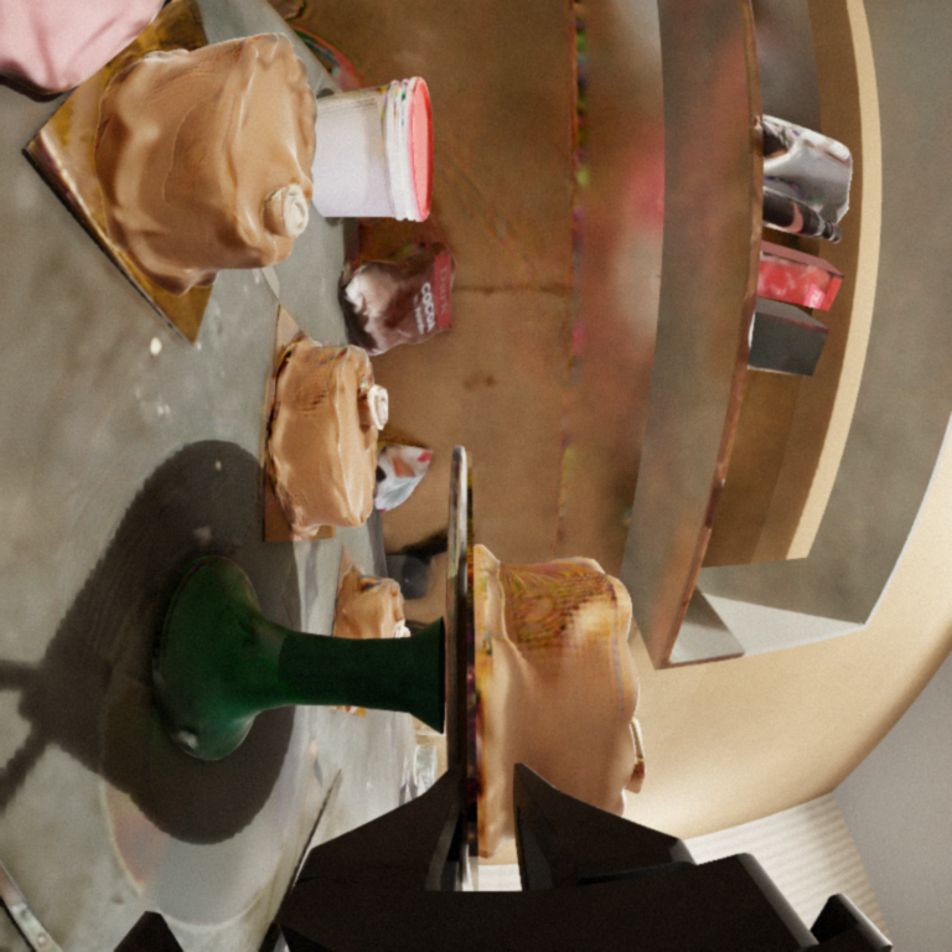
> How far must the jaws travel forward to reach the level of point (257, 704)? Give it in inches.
Something like 4.6 inches.
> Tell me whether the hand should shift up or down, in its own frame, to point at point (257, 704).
Move down.
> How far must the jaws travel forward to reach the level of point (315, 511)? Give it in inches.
Something like 11.5 inches.
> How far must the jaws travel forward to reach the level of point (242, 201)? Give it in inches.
Something like 1.9 inches.
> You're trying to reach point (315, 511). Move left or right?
Left!
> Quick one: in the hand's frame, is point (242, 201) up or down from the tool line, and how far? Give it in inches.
The up/down move of the end effector in its own frame that lines it up with point (242, 201) is 8.6 inches up.
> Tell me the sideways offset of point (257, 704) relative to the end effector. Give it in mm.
Should be 136 millimetres left.
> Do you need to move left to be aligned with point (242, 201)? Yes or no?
yes
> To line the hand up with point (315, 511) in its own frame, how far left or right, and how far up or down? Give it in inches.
Move the gripper 6.0 inches left and 2.4 inches up.
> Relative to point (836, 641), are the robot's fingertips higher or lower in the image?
The robot's fingertips are lower in the image.
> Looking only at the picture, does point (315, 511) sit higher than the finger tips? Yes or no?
Yes.
